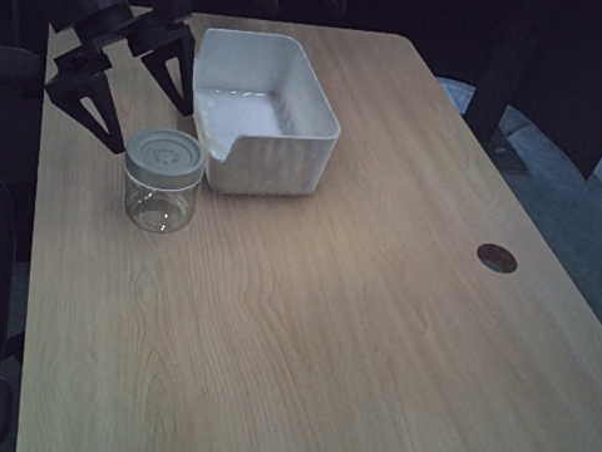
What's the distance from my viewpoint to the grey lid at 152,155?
68.1 centimetres
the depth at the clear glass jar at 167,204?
67.7 centimetres
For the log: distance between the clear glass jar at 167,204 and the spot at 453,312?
31.8 centimetres
